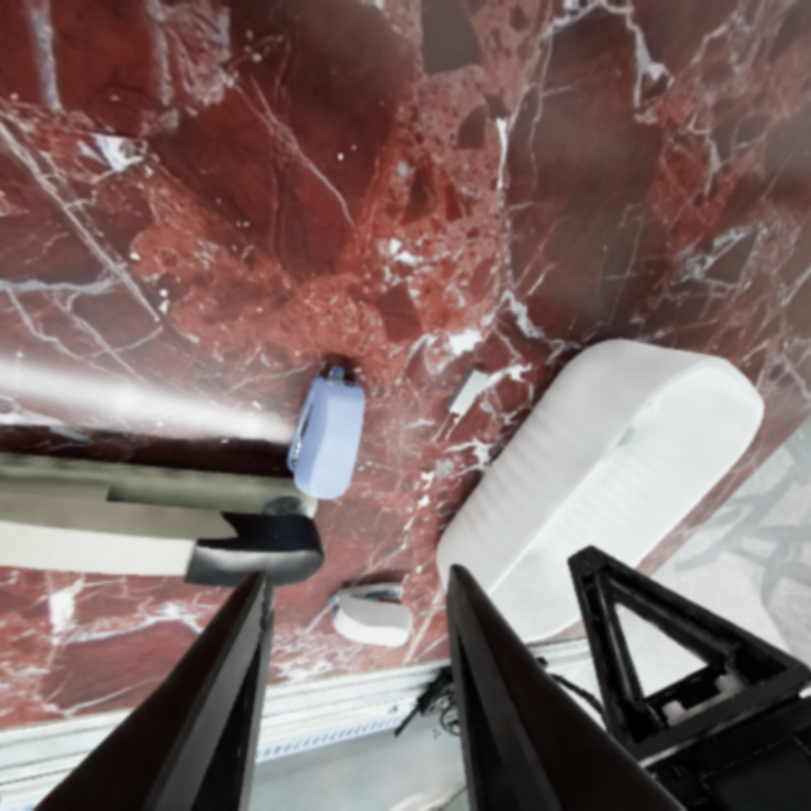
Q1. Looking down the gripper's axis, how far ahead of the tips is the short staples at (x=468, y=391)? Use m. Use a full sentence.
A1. The short staples at (x=468, y=391) lie ahead of the gripper tips, along the gripper axis, by 0.143 metres.

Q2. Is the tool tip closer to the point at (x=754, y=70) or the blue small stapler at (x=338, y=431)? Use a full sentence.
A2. Comparing distances from the fingertips to the point at (x=754, y=70) and to the blue small stapler at (x=338, y=431), the shorter one belongs to the blue small stapler at (x=338, y=431).

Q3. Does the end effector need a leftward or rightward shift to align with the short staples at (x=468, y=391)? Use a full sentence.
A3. To grasp the short staples at (x=468, y=391), the jaws have to slide right.

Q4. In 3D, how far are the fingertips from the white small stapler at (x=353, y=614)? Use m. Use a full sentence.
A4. The straight-line distance between the gripper tips and the white small stapler at (x=353, y=614) is 0.213 metres.

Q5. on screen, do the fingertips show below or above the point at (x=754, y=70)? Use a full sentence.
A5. The fingertips appear below the point at (x=754, y=70) in the picture.

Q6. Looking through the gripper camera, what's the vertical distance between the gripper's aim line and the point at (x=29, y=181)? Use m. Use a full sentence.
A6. Seen from the wrist camera, the point at (x=29, y=181) sits off the gripper axis vertically, at 0.093 metres up.

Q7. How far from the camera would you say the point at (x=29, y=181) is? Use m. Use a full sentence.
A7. Relative to the camera, the point at (x=29, y=181) sits at a depth of 0.123 metres.

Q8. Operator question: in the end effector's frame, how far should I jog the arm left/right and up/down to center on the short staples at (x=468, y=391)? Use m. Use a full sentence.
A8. To line the gripper up with the short staples at (x=468, y=391) in its own frame, it should move 0.067 metres to the right and 0.014 metres down.

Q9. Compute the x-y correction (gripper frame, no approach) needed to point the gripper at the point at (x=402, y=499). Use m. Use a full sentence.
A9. In the end effector's frame, pointing the fingers straight at the point at (x=402, y=499) calls for a shift of 0.030 metres to the right and 0.099 metres down.

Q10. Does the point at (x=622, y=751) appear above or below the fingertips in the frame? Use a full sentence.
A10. In the frame, the point at (x=622, y=751) is below the fingertips.

